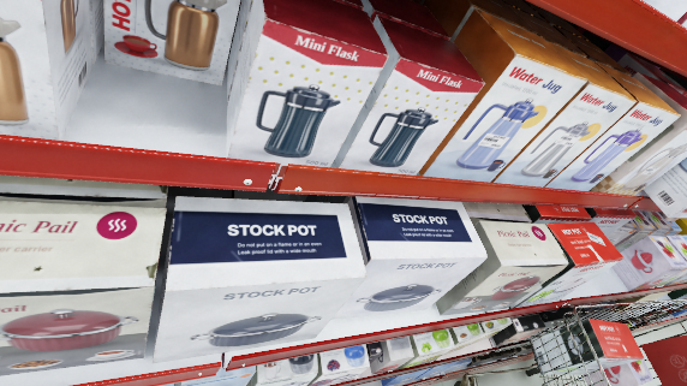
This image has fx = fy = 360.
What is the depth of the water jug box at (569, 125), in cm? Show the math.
Actual size: about 23.7 cm
Endpoints: (546, 183), (595, 62)
Apparent size = sqrt((595 - 546)^2 + (183 - 62)^2) = 131 px
Depth = focal length * actual size / apparent size = 360 * 23.7 / 131 = 65.1 cm
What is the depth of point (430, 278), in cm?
65.5
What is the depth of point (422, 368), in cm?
103.4
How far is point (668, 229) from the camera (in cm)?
126.5
